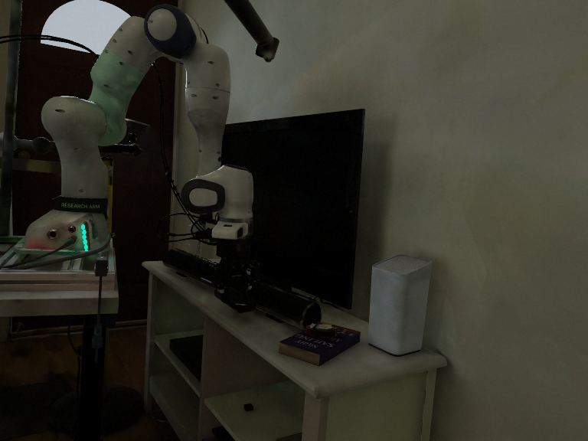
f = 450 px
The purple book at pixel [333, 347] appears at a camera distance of 0.94 meters.
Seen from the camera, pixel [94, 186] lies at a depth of 1.13 meters.
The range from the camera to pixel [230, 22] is 2.12 meters.
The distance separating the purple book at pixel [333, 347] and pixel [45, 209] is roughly 2.15 meters.
